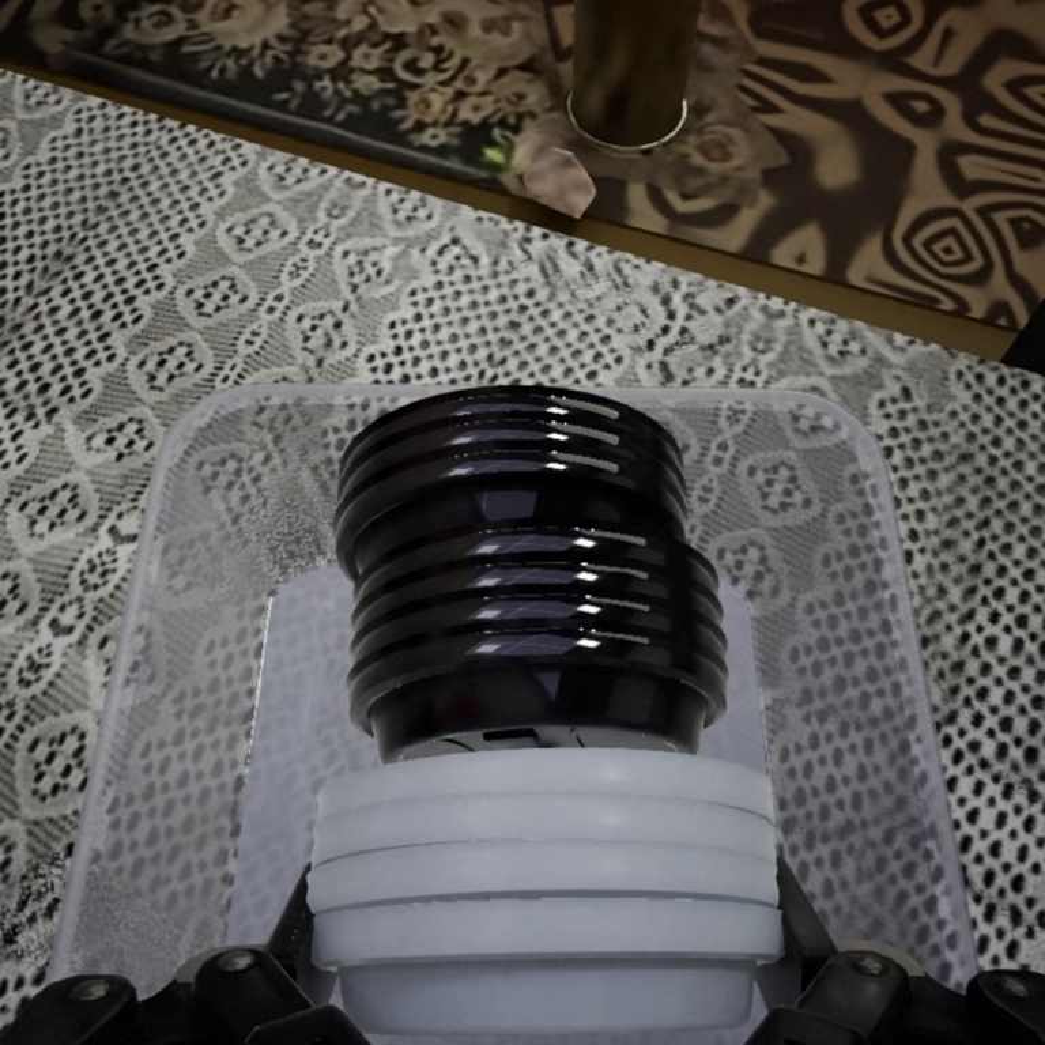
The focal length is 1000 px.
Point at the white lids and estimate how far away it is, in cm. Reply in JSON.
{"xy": [638, 883], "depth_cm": 14.2}
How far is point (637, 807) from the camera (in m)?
0.15
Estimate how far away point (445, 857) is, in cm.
14.4
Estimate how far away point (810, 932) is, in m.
0.15
